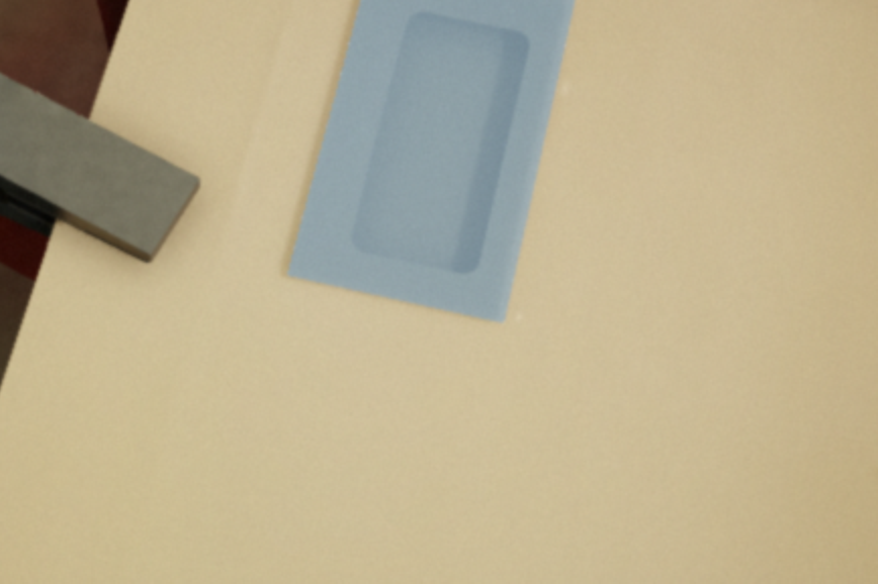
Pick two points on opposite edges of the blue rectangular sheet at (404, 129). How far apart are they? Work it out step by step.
Physical span ≈ 5.2 cm
Endpoints: (329, 113), (539, 159)
Span in the image = √((539 − 329)² + (159 − 113)²) = 215 px
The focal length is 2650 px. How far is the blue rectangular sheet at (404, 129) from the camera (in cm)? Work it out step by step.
Depth = focal length × physical span / span in the image = 2650 × 5.2 / 215 = 64.1 cm
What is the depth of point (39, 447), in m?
0.609
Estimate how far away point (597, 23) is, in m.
0.666
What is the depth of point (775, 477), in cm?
60.6
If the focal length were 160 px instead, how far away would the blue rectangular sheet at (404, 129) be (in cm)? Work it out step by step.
Depth = focal length × physical span / span in the image = 160 × 5.2 / 215 = 3.9 cm
